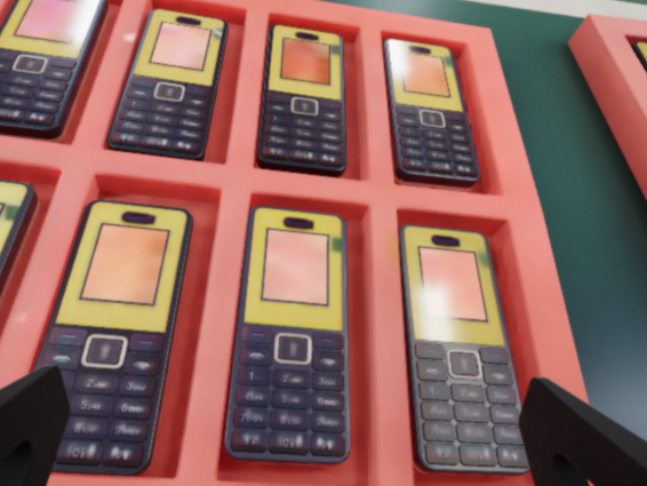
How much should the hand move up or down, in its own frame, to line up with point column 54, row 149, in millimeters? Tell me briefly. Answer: Target offset 6 mm up.
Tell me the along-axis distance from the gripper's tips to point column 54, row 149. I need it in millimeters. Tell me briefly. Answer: Point column 54, row 149: 149 mm.
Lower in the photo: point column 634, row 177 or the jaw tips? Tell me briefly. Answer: In the photo, the jaw tips appear lower than point column 634, row 177.
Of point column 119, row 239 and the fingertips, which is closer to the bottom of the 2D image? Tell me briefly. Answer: The fingertips are nearer the bottom of the 2D image than point column 119, row 239.
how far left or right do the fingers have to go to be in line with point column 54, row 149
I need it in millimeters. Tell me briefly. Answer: It comes to 121 mm to the left.
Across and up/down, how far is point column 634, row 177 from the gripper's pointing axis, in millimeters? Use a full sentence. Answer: The gripper should go 225 mm to the right and 43 mm down.
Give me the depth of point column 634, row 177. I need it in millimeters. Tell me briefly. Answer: Roughly 338 mm.
